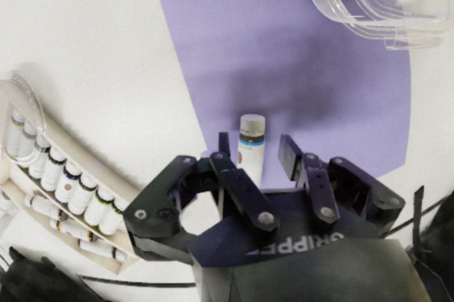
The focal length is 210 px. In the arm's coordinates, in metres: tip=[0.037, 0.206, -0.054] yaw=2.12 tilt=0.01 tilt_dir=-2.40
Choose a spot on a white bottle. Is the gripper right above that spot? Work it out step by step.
White bottle: pixel (49, 180)
Spot straight below the gripper: (252, 141)
Gap right in the image ~ -0.230 m
Gap up in the image ~ -0.065 m
Image right, in the arm's axes = (cos(yaw), sin(yaw)) = (cos(2.12), sin(2.12)) = (-0.522, 0.853)
Image up, in the arm's axes = (-sin(yaw), cos(yaw)) = (-0.853, -0.522)
Move = gap right * image right + gap up * image up = -0.230 * (-0.522, 0.853) + (-0.065) * (-0.853, -0.522) = (0.176, -0.162) m
Target = tip + move = (0.037, 0.206) + (0.176, -0.162) = (0.213, 0.044) m
Length of the move = sqrt(0.176**2 + (-0.162)**2) = 0.239 m
Lined up (within 0.02 m)? 0.239 >= 0.02, so no
